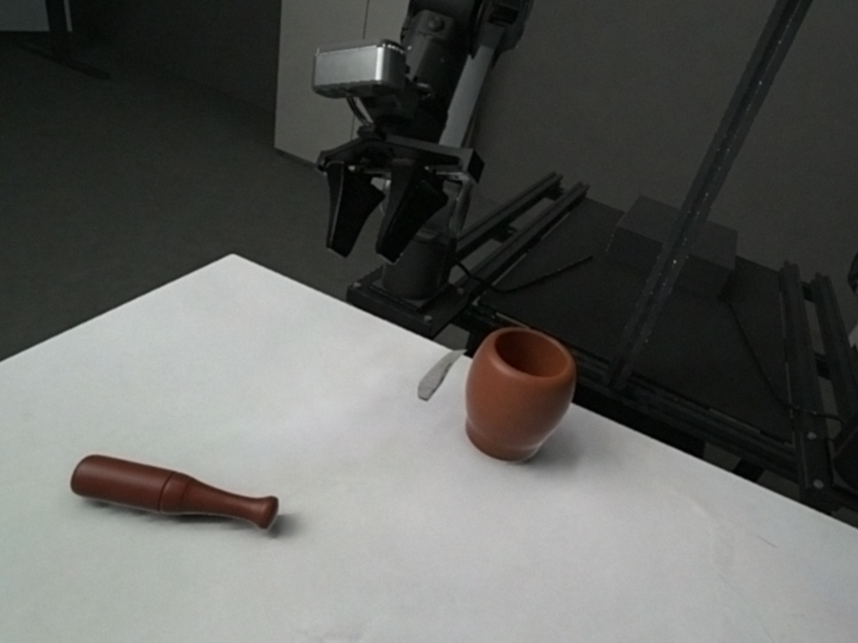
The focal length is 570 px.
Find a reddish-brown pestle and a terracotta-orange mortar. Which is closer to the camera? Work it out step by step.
Reddish-brown pestle: at (149, 480), depth ≈ 41.6 cm
Terracotta-orange mortar: at (502, 420), depth ≈ 52.0 cm
Comparison: 41.6 < 52.0
Closer to the camera: reddish-brown pestle
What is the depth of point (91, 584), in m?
0.377
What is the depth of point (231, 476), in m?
0.472
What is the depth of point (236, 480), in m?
0.470
